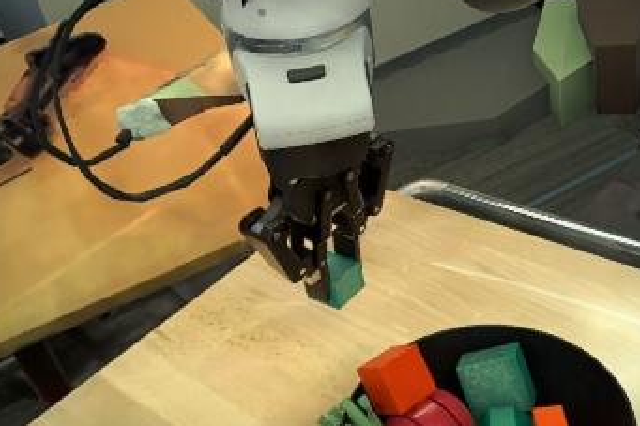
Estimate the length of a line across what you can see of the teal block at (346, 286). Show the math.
True span ≈ 3.5 cm
Edges: (346, 257), (346, 304)
Apparent span = 304 - 257 = 47 px
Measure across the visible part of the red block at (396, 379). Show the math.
True span ≈ 4.0 cm
Edges: (383, 351), (410, 409)
Apparent span = sqrt((410 - 383)^2 + (409 - 351)^2) = 64 px
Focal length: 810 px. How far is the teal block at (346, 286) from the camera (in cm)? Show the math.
Depth = focal length * true span / apparent span = 810 * 3.5 / 47 = 60.3 cm
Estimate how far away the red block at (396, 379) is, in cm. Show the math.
Depth = focal length * true span / apparent span = 810 * 4.0 / 64 = 50.6 cm
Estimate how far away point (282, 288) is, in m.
0.730
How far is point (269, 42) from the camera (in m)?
0.446
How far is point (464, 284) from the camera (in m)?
0.680
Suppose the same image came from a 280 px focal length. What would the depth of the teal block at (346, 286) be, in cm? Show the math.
Depth = focal length * true span / apparent span = 280 * 3.5 / 47 = 20.9 cm
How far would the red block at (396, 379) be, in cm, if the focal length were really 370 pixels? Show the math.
Depth = focal length * true span / apparent span = 370 * 4.0 / 64 = 23.1 cm
